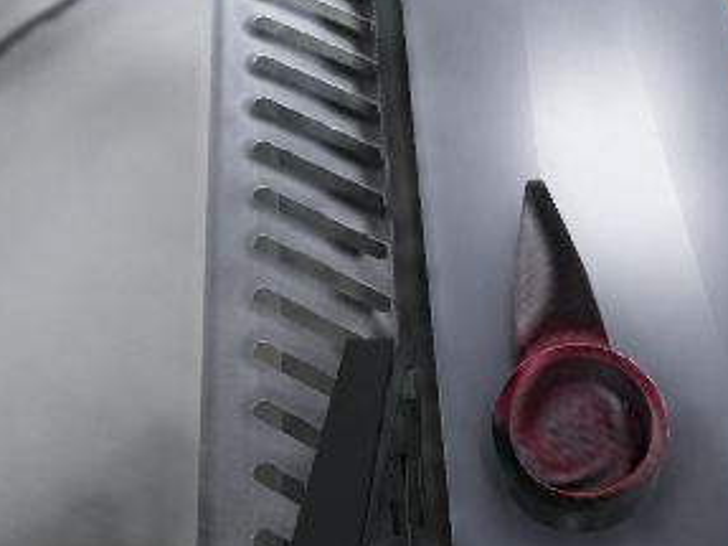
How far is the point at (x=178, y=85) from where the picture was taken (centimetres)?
The distance from the camera to the point at (x=178, y=85) is 29.0 centimetres.

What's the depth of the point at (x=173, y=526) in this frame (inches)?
The range from the camera to the point at (x=173, y=526) is 9.2 inches.

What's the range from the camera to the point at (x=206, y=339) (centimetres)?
The point at (x=206, y=339) appears at a camera distance of 25.3 centimetres.

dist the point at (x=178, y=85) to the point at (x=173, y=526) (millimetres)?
In the real scene, the point at (x=178, y=85) and the point at (x=173, y=526) are separated by 116 millimetres, point to point.

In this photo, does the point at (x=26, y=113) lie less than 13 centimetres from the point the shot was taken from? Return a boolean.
False

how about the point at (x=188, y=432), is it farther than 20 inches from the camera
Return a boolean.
False

